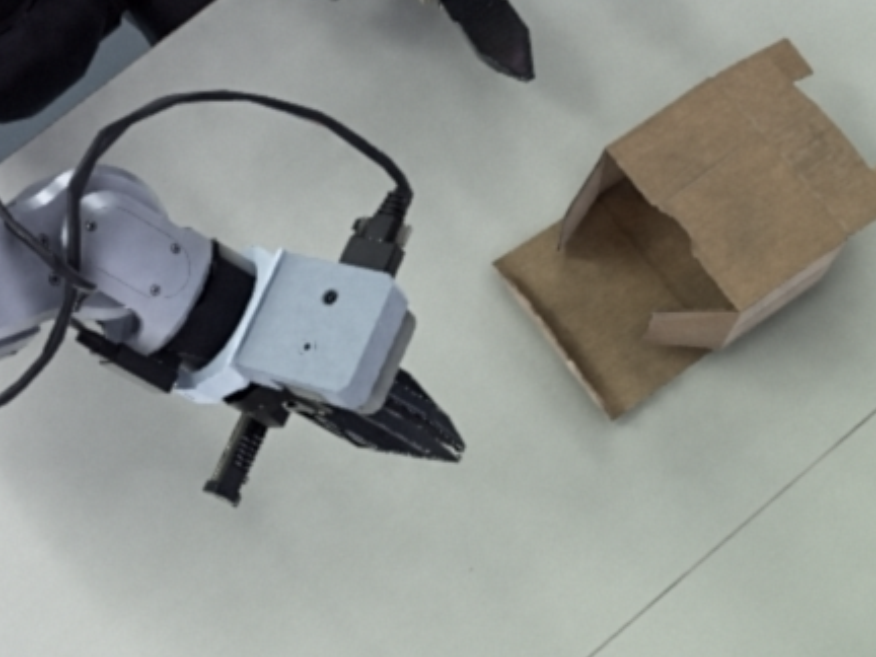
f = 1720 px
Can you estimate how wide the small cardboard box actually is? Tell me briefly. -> About 0.113 meters across.
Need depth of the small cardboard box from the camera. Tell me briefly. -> I'd estimate 0.871 meters.
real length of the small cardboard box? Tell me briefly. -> It's 0.172 meters long.
